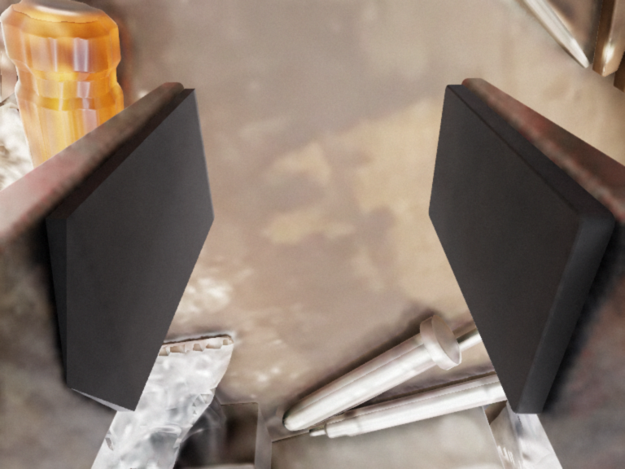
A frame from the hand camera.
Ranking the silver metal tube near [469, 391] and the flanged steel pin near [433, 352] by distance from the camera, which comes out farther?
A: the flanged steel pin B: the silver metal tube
B: the silver metal tube
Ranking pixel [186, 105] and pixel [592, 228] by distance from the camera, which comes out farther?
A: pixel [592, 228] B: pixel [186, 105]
B: pixel [186, 105]
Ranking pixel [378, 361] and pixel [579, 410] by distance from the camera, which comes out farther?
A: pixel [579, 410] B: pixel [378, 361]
B: pixel [378, 361]
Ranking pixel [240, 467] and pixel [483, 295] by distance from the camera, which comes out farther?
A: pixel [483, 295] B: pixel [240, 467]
B: pixel [240, 467]
